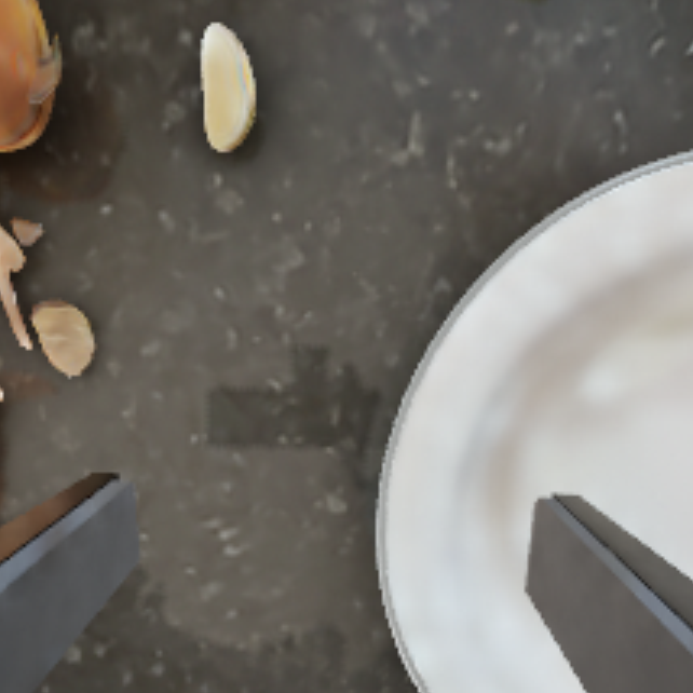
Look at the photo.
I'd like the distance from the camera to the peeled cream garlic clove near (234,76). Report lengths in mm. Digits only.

163

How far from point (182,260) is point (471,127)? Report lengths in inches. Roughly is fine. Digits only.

4

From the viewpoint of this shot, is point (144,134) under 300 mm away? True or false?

True.

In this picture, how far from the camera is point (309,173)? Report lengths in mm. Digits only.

180

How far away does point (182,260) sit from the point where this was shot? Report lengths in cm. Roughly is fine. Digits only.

17

